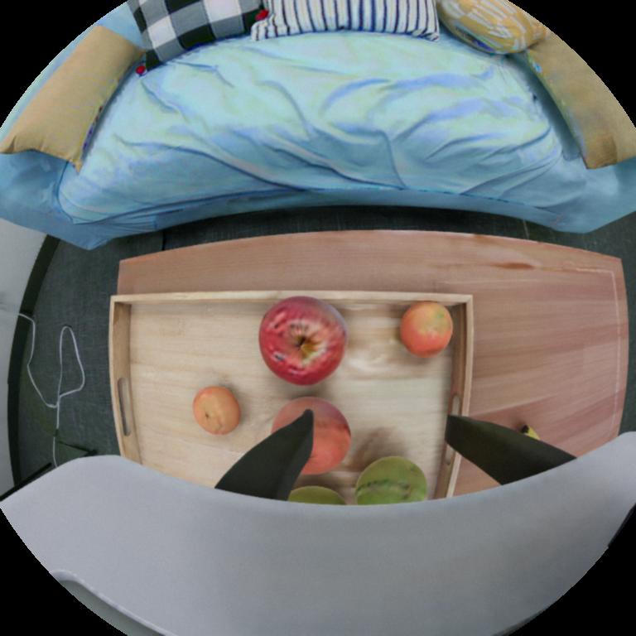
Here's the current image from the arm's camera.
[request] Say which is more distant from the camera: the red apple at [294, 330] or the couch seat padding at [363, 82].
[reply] Farther: the couch seat padding
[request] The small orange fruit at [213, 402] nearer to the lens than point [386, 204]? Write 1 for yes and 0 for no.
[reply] 1
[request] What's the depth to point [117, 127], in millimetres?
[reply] 331 millimetres, roughly.
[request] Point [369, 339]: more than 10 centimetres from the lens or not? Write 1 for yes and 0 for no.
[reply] 1
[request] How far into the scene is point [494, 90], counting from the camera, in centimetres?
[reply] Depth: 28.5 centimetres.
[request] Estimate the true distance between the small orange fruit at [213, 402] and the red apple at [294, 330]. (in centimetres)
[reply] 11.6 centimetres or so.
